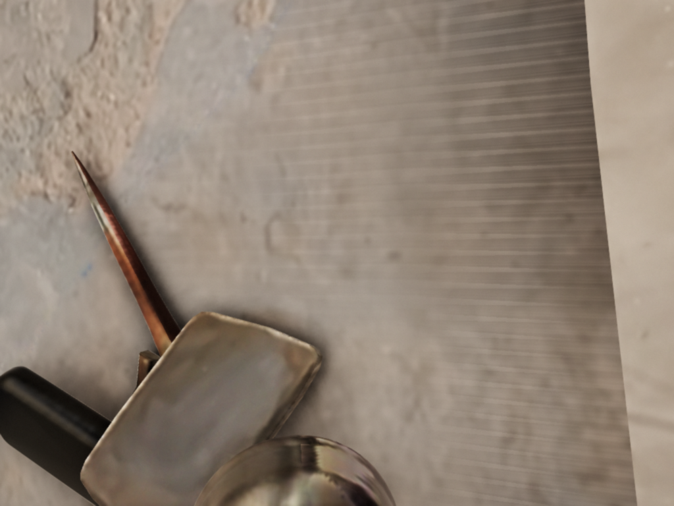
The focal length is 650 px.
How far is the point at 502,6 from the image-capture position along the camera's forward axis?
227mm

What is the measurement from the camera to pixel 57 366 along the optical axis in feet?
1.04

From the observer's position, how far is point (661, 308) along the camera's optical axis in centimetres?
21.1

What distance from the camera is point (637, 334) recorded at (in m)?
0.21

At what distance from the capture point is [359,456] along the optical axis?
0.15 meters

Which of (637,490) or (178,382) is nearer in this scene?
(637,490)

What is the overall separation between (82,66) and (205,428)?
17.6cm

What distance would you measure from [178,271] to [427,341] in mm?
116

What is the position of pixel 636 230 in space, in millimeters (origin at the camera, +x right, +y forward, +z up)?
(99, 213, 7)

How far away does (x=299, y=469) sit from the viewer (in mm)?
141

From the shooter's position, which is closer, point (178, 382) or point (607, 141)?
point (607, 141)

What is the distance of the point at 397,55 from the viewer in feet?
0.80

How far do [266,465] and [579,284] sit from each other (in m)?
0.13

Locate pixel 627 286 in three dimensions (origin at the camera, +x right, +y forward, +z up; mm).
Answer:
(97, 215, -11)

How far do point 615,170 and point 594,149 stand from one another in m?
0.01

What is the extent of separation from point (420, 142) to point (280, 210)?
0.210 feet

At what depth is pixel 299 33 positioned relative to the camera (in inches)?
10.14

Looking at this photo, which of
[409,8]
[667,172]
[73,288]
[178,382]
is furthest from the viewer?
[73,288]

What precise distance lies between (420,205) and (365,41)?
6.7cm

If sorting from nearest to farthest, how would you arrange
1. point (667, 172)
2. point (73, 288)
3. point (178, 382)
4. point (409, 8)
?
point (667, 172) → point (409, 8) → point (178, 382) → point (73, 288)

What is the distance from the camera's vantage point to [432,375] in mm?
244

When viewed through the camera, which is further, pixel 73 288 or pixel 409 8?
pixel 73 288

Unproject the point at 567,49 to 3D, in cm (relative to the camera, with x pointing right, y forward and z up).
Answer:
(7.8, 21.9, 6.9)
